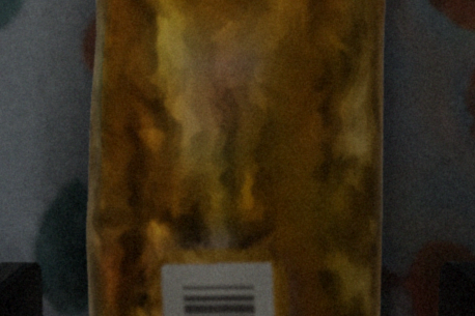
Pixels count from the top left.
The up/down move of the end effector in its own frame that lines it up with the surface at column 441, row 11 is 65 millimeters up.
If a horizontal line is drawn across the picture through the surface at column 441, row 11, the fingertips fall below it.
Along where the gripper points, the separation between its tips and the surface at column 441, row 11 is 15 millimeters.
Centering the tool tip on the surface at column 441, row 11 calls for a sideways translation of 50 millimeters right.
